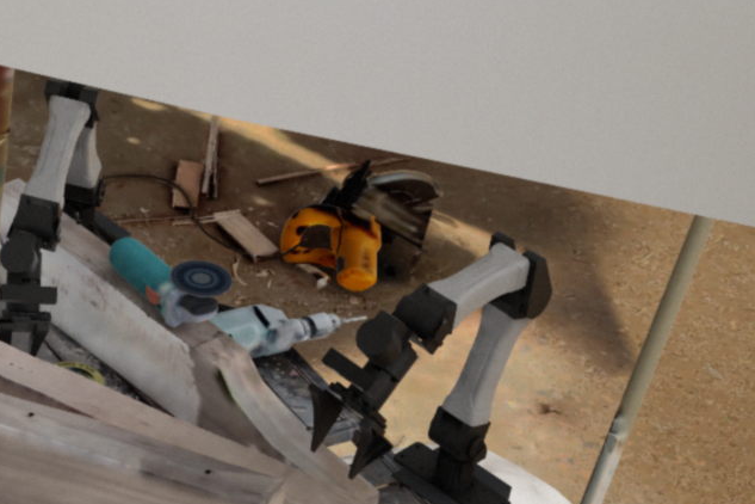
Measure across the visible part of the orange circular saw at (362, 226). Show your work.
Real size ≈ 34.0 cm
Edges: (312, 265), (429, 176)
Size in the image = sqrt((429 - 312)^2 + (265 - 176)^2) = 147 px
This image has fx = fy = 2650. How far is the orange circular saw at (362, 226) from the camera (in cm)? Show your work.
Distance from the camera = focal length * real size / size in the image = 2650 * 34.0 / 147 = 612.9 cm
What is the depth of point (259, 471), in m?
3.970
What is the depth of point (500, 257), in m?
4.063
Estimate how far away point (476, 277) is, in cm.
401.3
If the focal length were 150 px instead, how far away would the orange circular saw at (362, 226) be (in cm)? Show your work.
Distance from the camera = focal length * real size / size in the image = 150 * 34.0 / 147 = 34.7 cm
